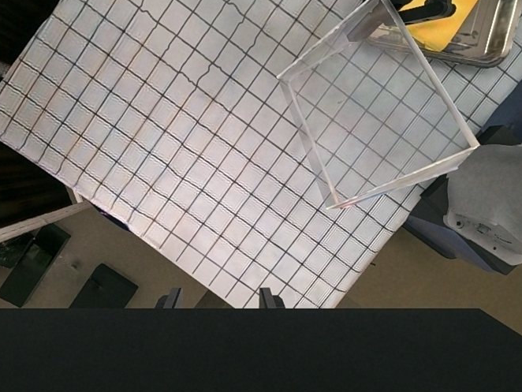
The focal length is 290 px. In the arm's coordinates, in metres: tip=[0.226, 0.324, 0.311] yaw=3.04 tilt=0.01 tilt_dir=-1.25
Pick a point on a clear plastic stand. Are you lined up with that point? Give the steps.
Clear plastic stand: at (363, 150)
Going straight down, the gripper lands at: (226, 206)
Gap right in the picture ~ 0.146 m
Gap up in the picture ~ 0.102 m
Picture right, in the arm's axes = (cos(yaw), sin(yaw)) = (cos(3.04), sin(3.04)) = (-0.995, 0.101)
Picture up, in the arm's axes = (-sin(yaw), cos(yaw)) = (-0.101, -0.995)
Move = gap right * picture right + gap up * picture up = 0.146 * (-0.995, 0.101) + 0.102 * (-0.101, -0.995) = (-0.156, -0.087) m
Goal = tip + move = (0.226, 0.324) + (-0.156, -0.087) = (0.070, 0.237) m
Distance to move = sqrt((-0.156)**2 + (-0.087)**2) = 0.179 m
Lined up (within 0.02 m)? 0.179 >= 0.02, so no
